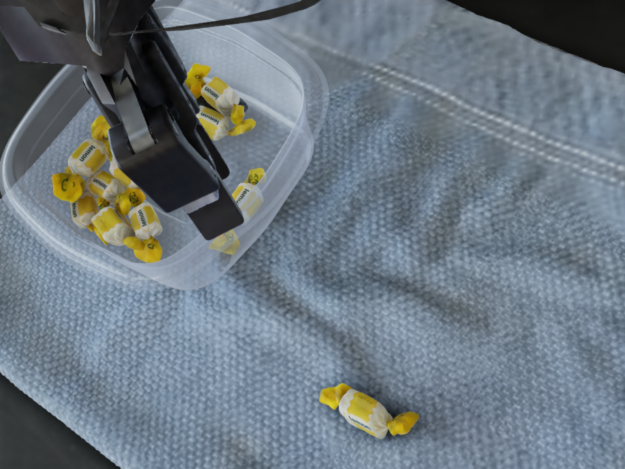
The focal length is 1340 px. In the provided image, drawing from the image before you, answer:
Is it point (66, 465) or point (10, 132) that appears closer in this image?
point (66, 465)

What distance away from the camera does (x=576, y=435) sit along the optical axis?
65.1 cm

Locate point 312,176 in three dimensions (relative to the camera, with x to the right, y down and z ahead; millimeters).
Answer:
(0, -33, 775)

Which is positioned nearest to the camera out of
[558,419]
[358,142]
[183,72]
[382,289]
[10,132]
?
[183,72]

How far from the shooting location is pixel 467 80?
77.8 centimetres

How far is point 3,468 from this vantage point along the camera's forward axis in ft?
2.451

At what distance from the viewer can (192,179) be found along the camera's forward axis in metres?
0.566

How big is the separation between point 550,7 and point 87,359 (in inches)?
13.42

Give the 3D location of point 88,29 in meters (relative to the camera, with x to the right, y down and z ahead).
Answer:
(-0.062, -0.057, 0.371)

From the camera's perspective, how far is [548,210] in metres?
0.720

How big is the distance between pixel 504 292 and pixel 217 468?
176 mm

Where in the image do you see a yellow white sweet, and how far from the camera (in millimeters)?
[109,218], 782 millimeters

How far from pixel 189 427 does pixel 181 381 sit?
0.096 ft

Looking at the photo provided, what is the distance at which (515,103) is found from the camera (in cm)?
76.0

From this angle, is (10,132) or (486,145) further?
(10,132)

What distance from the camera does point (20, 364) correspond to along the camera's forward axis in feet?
2.510

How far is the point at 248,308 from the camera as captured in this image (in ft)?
2.425

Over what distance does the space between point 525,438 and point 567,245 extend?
10.9 cm
